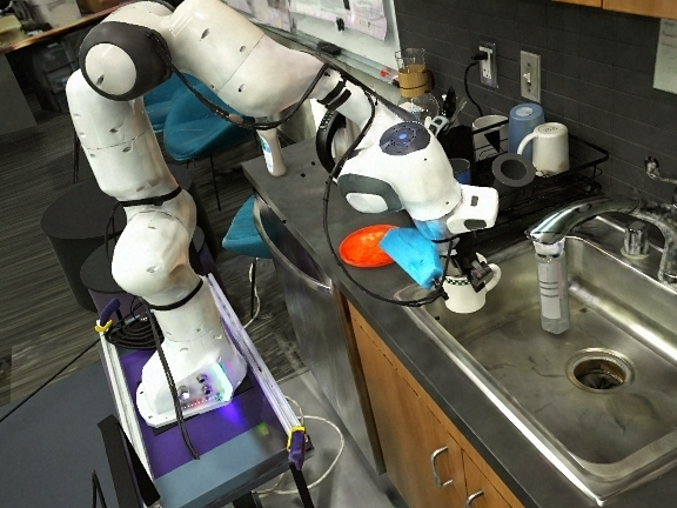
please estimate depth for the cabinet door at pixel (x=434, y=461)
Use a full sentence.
In camera coordinates, the cabinet door at pixel (x=434, y=461) has a depth of 1.16 meters.
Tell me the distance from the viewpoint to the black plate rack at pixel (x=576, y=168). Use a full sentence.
The estimated depth of the black plate rack at pixel (x=576, y=168) from the camera is 1.26 meters.
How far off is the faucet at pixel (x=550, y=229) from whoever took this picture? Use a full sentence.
From the viewpoint of this photo, the faucet at pixel (x=550, y=229) is 1.00 meters away.
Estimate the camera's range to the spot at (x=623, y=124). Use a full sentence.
The estimated depth of the spot at (x=623, y=124) from the camera is 1.27 meters.
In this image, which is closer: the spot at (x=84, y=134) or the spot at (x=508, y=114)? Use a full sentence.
The nearer to the camera, of the spot at (x=84, y=134) and the spot at (x=508, y=114), is the spot at (x=84, y=134).
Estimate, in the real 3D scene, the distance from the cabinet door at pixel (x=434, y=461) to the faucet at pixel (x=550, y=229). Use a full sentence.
As the crow flies, the cabinet door at pixel (x=434, y=461) to the faucet at pixel (x=550, y=229) is 0.48 meters.
